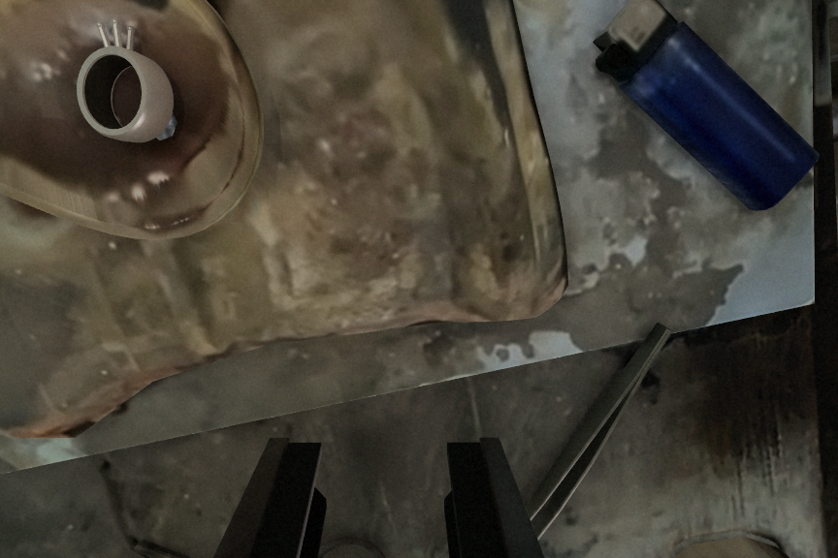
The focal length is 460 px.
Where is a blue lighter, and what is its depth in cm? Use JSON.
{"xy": [764, 171], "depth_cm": 14.8}
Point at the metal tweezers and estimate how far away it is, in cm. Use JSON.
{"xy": [606, 418], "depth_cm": 17.0}
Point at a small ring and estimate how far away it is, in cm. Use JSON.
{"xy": [98, 63], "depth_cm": 11.8}
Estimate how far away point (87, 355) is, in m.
0.16
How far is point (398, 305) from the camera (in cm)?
14.7
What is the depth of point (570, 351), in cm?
17.0
